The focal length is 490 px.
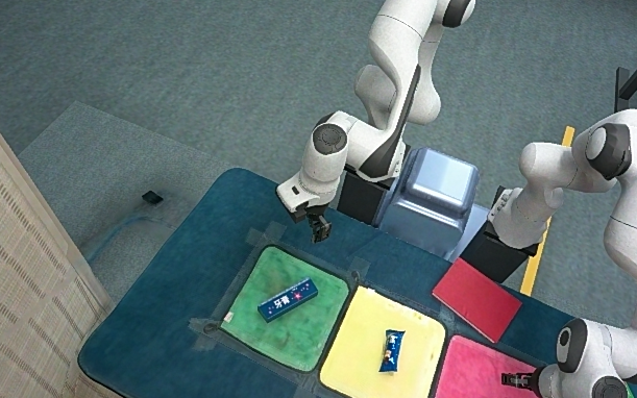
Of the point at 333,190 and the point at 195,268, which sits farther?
the point at 195,268

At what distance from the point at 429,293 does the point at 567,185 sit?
48.3cm

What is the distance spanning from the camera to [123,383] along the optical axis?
47.89 inches

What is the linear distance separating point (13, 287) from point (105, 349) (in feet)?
1.334

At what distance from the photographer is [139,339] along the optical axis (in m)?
1.276

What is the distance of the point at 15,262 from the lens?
89.8 cm

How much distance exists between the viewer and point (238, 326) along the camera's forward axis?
1.315 metres

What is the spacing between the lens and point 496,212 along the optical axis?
62.25 inches

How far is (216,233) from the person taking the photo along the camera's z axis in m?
1.460

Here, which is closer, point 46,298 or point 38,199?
point 38,199

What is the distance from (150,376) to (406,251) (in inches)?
30.65

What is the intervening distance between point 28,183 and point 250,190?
2.409 feet

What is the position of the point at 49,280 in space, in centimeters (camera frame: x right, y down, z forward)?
(-55.6, 16.9, 103.8)

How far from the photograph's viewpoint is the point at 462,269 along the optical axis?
1.459 meters

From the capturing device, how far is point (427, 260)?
1483mm

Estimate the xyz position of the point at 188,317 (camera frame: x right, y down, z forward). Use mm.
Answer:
(-344, 313, 1319)

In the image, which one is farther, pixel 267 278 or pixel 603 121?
pixel 267 278
